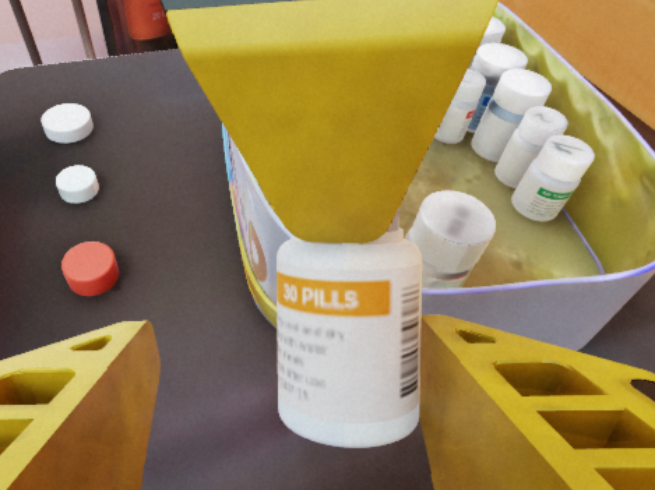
- How far are the fingers' ends from the standing bottle @ (548, 190)?
- Measured from the fingertips, the standing bottle @ (548, 190) is 10.2 in away.
- What side-to-side motion aligns the claw with point (217, 263)?
- The lateral offset of point (217, 263) from the gripper fingertips is 1.4 in left.
- does the tool need to go right to center on point (636, 344)
Reply YES or NO.
- YES.
- After a 4 in push forward along its pointing axis, is the end effector still shy of point (217, 263)? Reply YES or NO.
- YES.
- how far forward must the claw go to be level with point (641, 168)
- The remaining forward travel before the fingers are even with point (641, 168) is 6.6 in.
